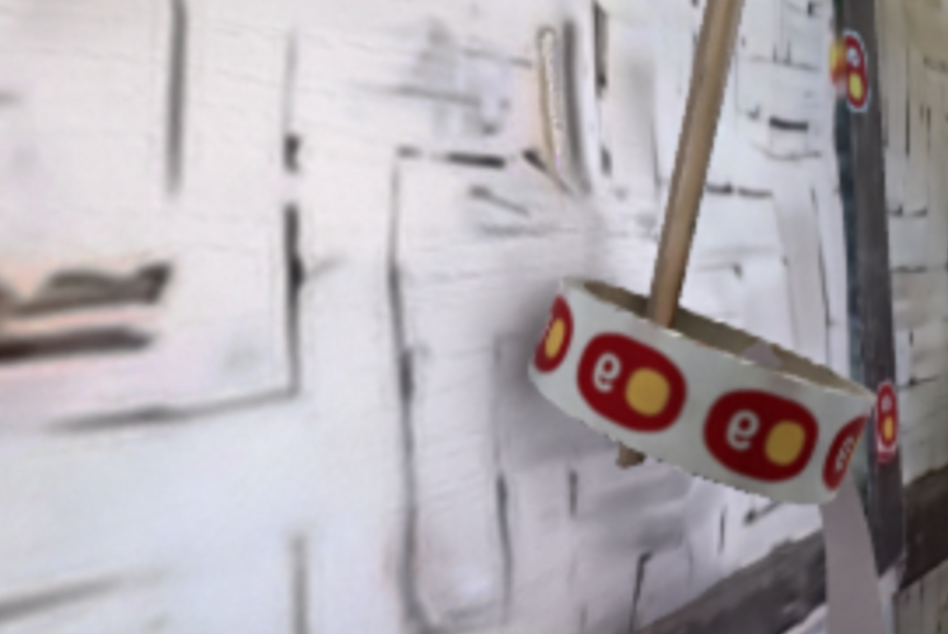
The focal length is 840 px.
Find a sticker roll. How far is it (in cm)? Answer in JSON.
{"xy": [729, 418], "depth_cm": 21.5}
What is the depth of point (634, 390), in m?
0.22
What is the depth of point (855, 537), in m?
0.29
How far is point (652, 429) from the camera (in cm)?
21.8
